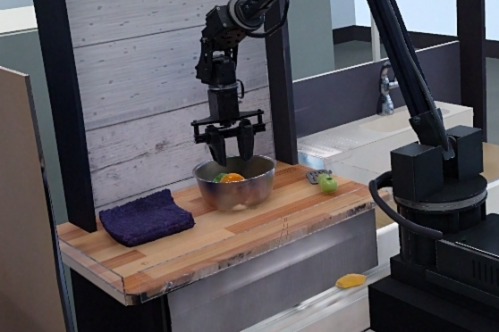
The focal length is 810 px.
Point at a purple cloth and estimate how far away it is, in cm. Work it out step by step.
Position in the image: (146, 225)
Opposite edges: (107, 232), (180, 207)
Size in the image = sqrt((180 - 107)^2 + (232 - 207)^2) = 77 px
Physical size ≈ 9.8 cm
Depth = focal length * physical size / size in the image = 810 * 9.8 / 77 = 103.1 cm
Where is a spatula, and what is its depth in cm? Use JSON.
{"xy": [332, 183], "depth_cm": 110.7}
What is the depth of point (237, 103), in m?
1.067
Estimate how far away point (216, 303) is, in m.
0.963
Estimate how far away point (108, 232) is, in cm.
99.8
